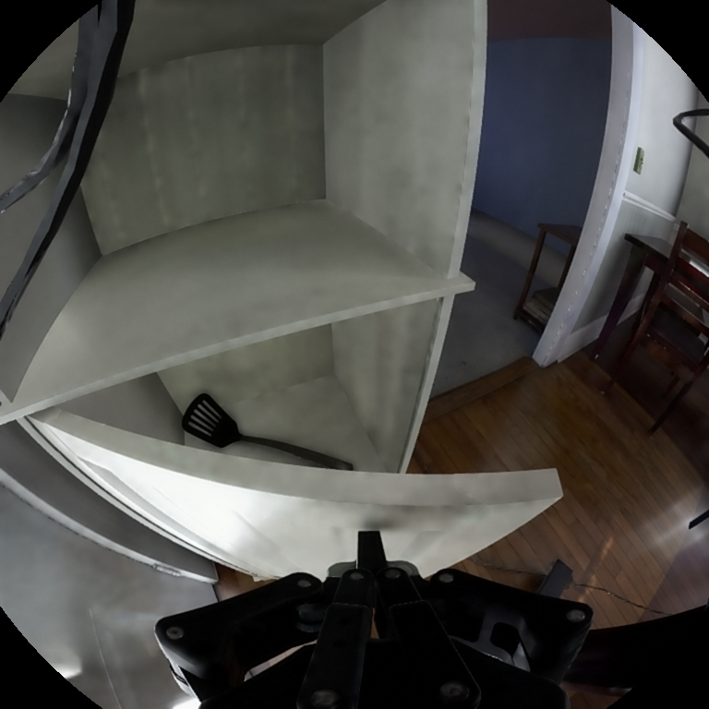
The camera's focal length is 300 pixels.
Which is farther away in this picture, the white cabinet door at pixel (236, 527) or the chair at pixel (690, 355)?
The chair

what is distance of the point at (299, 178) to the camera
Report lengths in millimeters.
~368 millimeters

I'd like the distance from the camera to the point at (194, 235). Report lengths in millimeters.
~306 millimeters

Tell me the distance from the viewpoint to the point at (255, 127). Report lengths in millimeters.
~296 millimeters

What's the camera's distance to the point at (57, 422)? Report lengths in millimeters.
~120 millimeters

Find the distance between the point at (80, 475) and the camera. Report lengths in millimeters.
~178 millimeters

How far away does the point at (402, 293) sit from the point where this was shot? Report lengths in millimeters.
~195 millimeters

